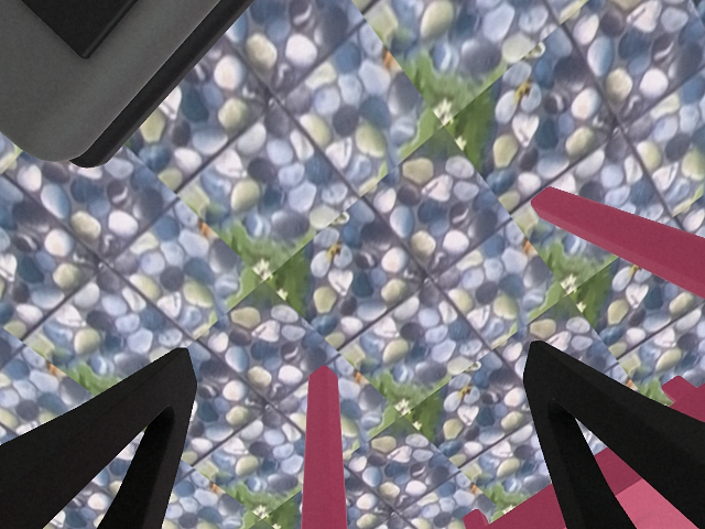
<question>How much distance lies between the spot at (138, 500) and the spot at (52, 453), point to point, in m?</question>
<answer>Around 0.035 m.</answer>
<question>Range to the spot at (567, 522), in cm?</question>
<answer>The depth is 9.6 cm.</answer>
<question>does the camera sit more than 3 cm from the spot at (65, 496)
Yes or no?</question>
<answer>yes</answer>
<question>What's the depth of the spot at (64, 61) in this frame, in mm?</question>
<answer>443 mm or so.</answer>
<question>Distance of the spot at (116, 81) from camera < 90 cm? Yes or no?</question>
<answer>yes</answer>
